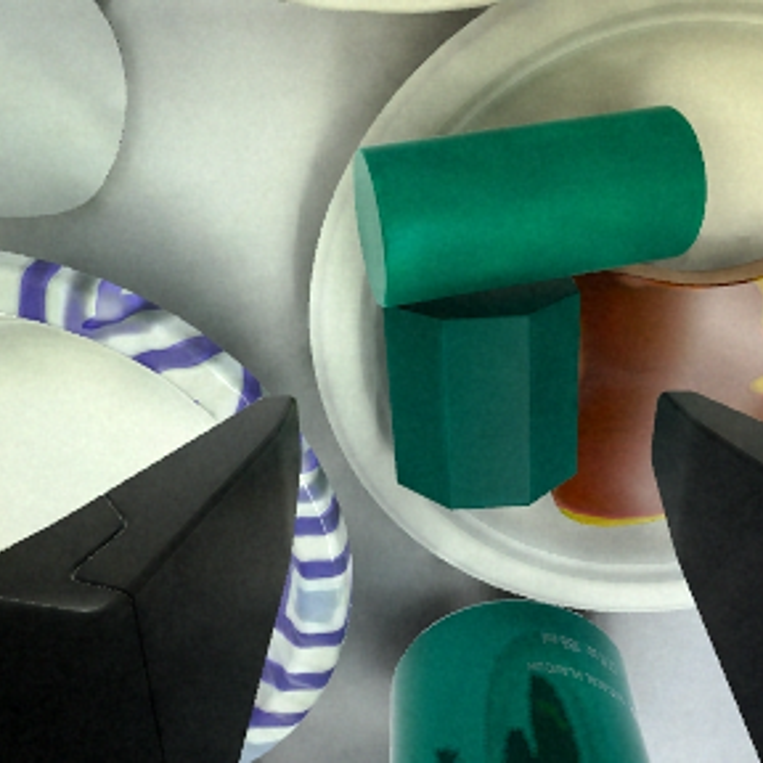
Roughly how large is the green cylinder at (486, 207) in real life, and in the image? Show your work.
Physical size ≈ 6.3 cm
Edge pixels: (358, 229), (704, 172)
Size in the image = √((704 - 358)² + (229 - 172)²) = 351 px
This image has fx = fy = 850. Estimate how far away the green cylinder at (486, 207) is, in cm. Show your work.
Depth = focal length · physical size / size in the image = 850 · 6.3 / 351 = 15.3 cm
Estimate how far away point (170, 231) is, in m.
0.189
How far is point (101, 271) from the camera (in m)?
0.193
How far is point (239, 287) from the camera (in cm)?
19.5
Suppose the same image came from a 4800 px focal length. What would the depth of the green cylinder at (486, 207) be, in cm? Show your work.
Depth = focal length · physical size / size in the image = 4800 · 6.3 / 351 = 86.2 cm
